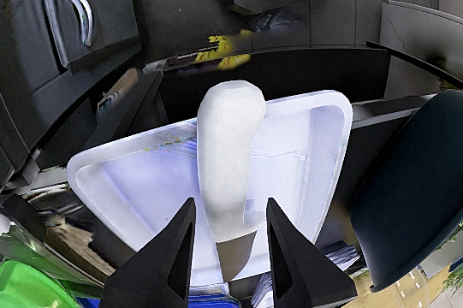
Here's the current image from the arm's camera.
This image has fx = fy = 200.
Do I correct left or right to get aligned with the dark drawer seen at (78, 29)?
Left, as far as I can tell.

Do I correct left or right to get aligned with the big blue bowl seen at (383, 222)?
Right, as far as I can tell.

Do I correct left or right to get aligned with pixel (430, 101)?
Right, as far as I can tell.

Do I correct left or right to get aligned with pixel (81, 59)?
Left, as far as I can tell.

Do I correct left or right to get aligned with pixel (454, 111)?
Right, as far as I can tell.

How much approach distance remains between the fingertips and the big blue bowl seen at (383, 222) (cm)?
That'd be 1.5cm.

